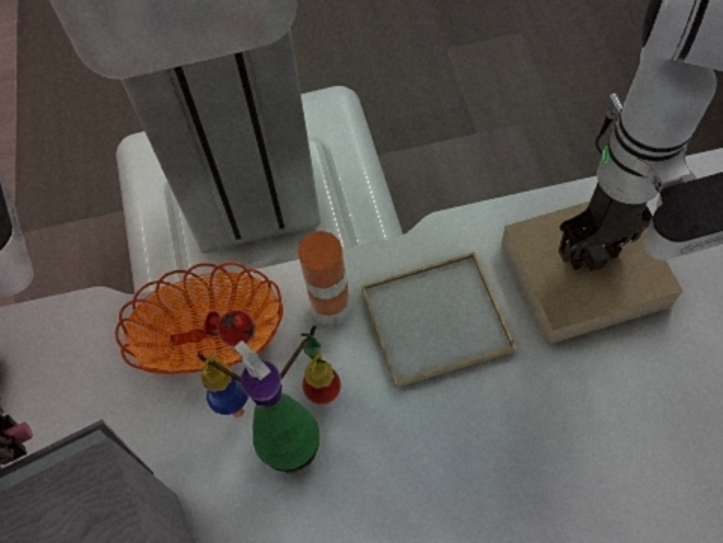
Which is the far one, the star at pixel <262, 370> or the orange basket at pixel <256, 308>?
orange basket
what depth is the tree at pixel <277, 432> at
Give it in millimeters. Leave out the unit.
697
Which is nearer in depth, the shallow square tray at pixel <448, 325> or the spot at pixel <535, 168>?
shallow square tray at pixel <448, 325>
Work out how far the ball at pixel <318, 394> is from the camera's viewpoint. Give it in millimeters. Leave out the unit.
790
distance camera the orange lid at pixel <317, 251>
Give it in millimeters. Leave out the unit.
764
Can you tell how far the container at pixel <327, 309> is from the camera in millimeters? Leave out the unit.
835
Find the depth of the spot at pixel <18, 56>. Give it in millimeters. Leave out the unit.
2062
